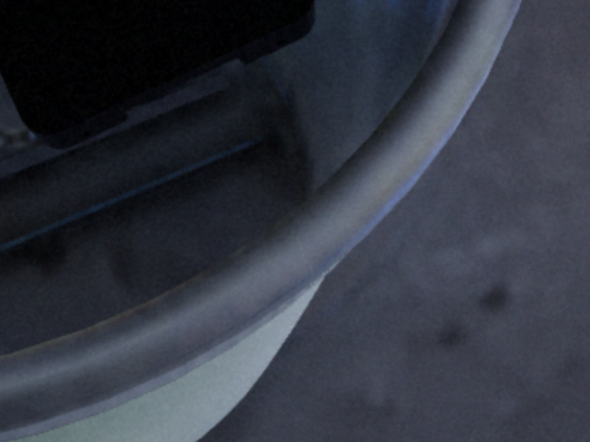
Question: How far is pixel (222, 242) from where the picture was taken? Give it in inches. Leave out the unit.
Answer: 19.5

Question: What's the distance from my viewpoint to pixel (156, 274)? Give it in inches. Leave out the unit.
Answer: 19.3

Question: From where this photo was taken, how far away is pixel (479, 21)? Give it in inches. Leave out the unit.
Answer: 9.8

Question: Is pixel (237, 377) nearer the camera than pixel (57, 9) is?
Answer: No.

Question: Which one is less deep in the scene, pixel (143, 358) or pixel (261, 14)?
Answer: pixel (143, 358)

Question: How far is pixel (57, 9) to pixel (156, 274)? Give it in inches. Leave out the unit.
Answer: 8.7

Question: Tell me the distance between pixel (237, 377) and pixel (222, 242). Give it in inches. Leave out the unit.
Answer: 5.0

